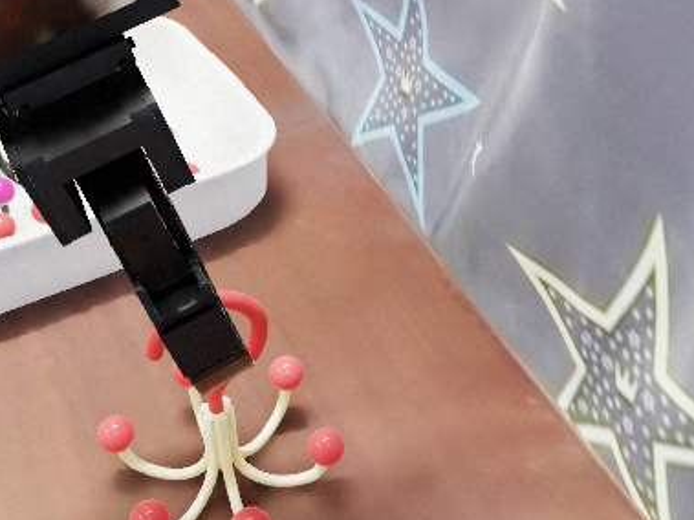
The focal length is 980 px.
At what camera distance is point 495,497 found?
0.547 metres

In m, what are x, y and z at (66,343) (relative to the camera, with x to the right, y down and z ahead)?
(-0.175, 0.051, 0.636)

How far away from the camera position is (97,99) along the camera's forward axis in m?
0.349

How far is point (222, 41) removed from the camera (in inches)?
36.00

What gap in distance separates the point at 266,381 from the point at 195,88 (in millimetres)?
302

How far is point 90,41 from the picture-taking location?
0.338m

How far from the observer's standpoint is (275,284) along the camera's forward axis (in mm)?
672

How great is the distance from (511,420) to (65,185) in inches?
12.81

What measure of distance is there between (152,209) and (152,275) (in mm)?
38

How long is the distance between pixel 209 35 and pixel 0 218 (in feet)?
1.110

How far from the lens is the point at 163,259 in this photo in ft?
1.261

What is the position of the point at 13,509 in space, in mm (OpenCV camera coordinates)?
(-176, 131, 548)

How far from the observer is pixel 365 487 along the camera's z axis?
0.553 meters

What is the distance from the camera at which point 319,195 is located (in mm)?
743

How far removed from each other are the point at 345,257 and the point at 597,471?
22.9 centimetres

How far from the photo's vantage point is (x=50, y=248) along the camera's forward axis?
0.625 metres

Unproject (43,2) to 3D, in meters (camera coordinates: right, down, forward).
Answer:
(-0.070, -0.060, 0.227)
